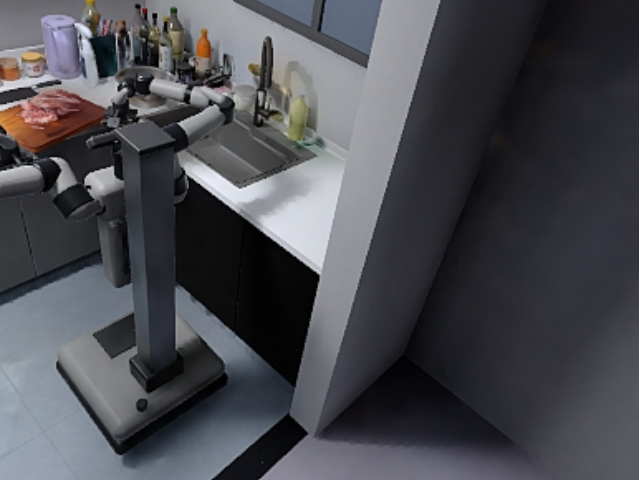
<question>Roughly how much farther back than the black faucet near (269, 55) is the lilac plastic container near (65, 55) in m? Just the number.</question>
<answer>0.34</answer>
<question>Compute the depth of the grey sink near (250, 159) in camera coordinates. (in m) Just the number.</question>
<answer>2.51</answer>
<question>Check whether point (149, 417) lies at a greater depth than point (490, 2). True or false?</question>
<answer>True.</answer>
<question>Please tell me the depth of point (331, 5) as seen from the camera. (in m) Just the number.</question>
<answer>2.03</answer>
